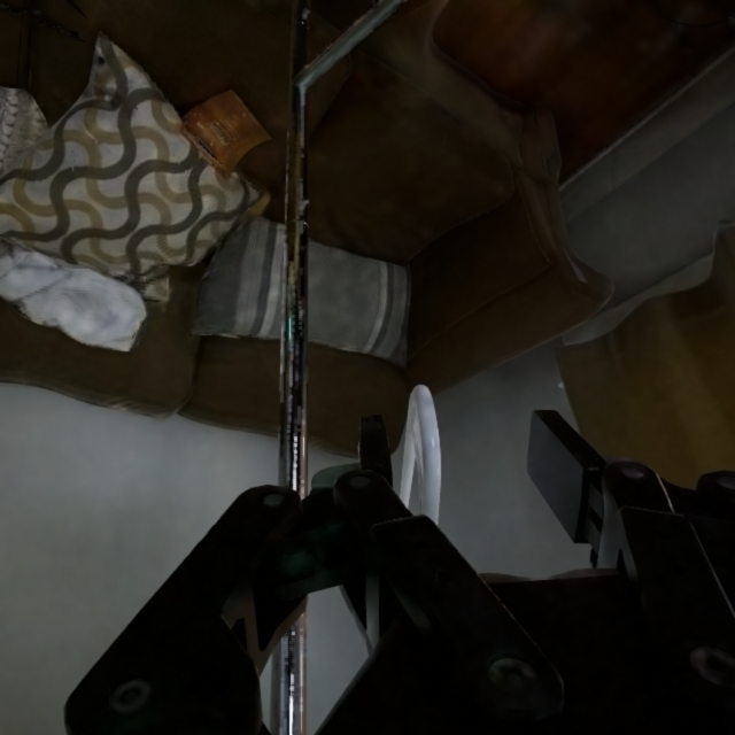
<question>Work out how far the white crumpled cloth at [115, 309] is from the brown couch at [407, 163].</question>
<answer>It's about 75.4 centimeters.</answer>
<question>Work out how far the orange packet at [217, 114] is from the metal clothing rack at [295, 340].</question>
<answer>It's about 83.3 centimeters.</answer>
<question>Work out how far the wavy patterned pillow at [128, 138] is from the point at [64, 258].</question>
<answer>It's about 29.2 centimeters.</answer>
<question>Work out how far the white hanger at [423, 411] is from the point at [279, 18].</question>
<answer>It's about 107.5 centimeters.</answer>
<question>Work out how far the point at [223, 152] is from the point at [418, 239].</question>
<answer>It's about 60.4 centimeters.</answer>
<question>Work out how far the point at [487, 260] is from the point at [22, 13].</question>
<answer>It's about 113.0 centimeters.</answer>
